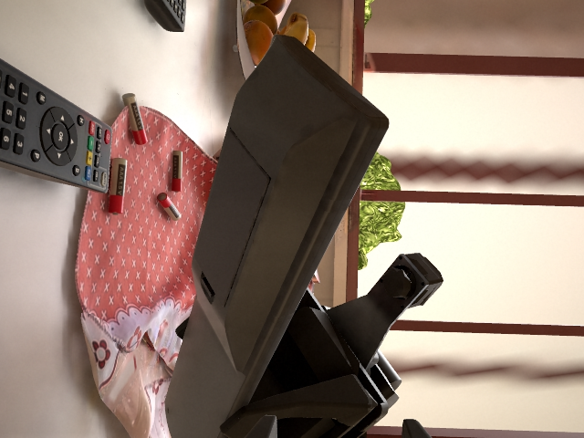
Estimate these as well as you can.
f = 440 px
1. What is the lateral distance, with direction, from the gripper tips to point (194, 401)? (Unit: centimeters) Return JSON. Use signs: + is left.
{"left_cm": 6.7}
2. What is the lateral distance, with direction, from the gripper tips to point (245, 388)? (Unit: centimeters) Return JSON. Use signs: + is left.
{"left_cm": 3.7}
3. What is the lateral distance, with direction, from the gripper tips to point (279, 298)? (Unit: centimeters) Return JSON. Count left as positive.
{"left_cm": 2.0}
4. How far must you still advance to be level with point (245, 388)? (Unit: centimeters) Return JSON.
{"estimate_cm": 6.4}
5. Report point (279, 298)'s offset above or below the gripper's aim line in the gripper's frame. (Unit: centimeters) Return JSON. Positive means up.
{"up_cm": 0.8}
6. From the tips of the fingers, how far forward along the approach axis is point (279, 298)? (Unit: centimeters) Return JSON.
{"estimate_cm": 4.9}
